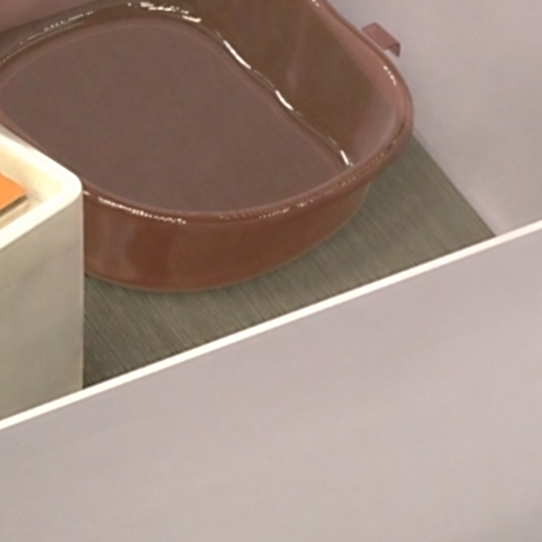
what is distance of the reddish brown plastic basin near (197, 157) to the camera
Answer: Around 346 cm.
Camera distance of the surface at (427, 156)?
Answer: Around 348 cm.
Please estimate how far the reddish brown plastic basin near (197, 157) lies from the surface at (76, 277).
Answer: Around 40 cm.
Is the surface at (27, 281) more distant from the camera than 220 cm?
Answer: Yep.
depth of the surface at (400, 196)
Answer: Around 345 cm.
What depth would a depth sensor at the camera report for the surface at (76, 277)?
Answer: Around 308 cm.
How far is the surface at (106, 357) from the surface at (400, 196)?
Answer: Around 33 cm.
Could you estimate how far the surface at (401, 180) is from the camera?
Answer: Around 346 cm.
